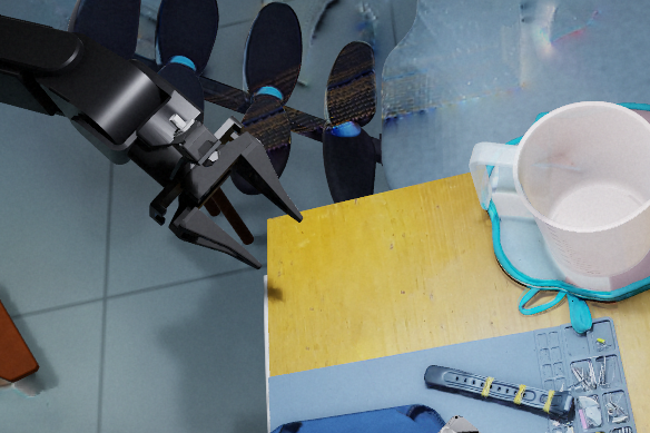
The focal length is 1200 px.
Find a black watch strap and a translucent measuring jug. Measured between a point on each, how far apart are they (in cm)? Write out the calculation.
Black watch strap: pixel (476, 385), depth ≈ 104.7 cm
Translucent measuring jug: pixel (594, 167), depth ≈ 111.0 cm
Gap in the image plane ≈ 22.0 cm
Depth gap = 111.0 - 104.7 = 6.3 cm
Straight-line distance = √(gap in the image plane² + depth gap²) = √(22.0² + 6.3²) = 22.9 cm
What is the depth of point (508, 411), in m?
1.04
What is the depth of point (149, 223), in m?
2.31
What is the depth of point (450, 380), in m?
1.06
